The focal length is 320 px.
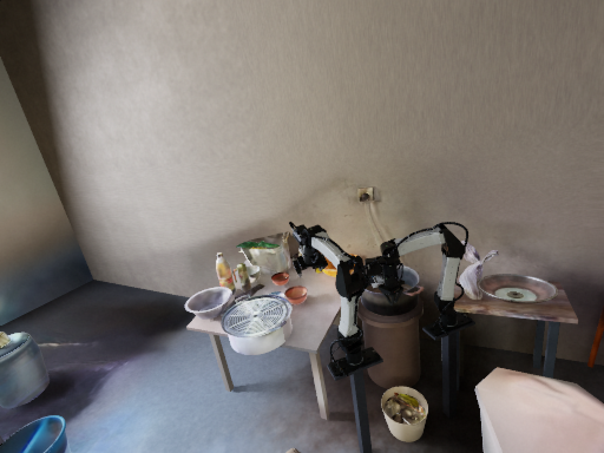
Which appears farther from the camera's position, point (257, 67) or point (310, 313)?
point (257, 67)

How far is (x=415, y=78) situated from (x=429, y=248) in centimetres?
91.5

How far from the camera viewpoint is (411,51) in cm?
153.4

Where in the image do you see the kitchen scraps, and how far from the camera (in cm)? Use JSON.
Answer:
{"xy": [411, 413], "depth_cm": 149.1}

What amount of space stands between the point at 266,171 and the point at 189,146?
0.684m

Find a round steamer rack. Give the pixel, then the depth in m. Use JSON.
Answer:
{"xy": [260, 313], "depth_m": 1.528}

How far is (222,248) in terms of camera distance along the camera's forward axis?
8.596 feet

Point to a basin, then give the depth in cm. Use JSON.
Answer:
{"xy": [216, 297], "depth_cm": 188.8}

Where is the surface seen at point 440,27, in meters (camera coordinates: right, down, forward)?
(0.632, -0.906, 1.455)

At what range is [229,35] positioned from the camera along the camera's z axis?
191.1 cm

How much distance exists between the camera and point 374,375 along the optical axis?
178.6 centimetres

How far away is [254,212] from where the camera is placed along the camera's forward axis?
2.324m

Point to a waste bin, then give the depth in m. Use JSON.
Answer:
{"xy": [405, 434], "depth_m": 1.440}

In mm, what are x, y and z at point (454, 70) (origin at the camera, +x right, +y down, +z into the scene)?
(713, -730, 1491)

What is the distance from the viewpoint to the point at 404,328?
1609 mm

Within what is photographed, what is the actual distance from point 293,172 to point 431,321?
1284 mm

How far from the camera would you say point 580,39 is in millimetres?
1283

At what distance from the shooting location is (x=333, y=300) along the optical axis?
172.4 centimetres

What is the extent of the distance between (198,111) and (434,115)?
5.044ft

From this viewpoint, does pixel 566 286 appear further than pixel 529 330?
No

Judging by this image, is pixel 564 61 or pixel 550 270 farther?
pixel 550 270
